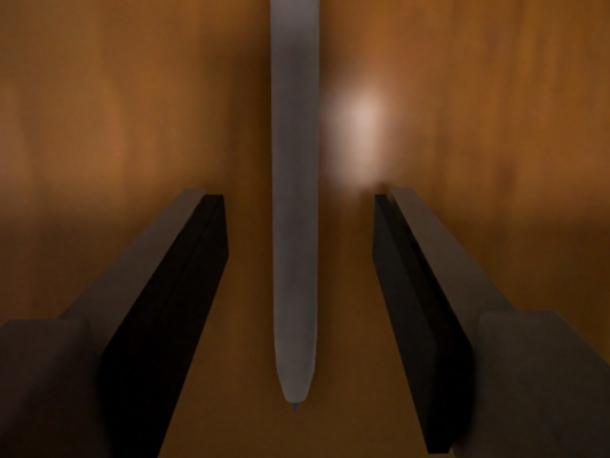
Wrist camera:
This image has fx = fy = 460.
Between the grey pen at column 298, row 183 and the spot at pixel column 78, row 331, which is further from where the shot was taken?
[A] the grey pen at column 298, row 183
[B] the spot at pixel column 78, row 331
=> A
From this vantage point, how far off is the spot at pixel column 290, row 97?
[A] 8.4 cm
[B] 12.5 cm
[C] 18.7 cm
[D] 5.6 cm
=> A
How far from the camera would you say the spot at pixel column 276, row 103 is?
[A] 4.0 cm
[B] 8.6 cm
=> B
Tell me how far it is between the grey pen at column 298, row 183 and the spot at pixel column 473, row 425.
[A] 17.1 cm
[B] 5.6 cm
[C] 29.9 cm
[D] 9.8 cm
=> B
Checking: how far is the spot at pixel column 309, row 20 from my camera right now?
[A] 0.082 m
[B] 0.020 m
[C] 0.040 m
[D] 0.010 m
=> A
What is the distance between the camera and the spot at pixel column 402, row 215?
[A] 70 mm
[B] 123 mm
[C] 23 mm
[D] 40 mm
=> A
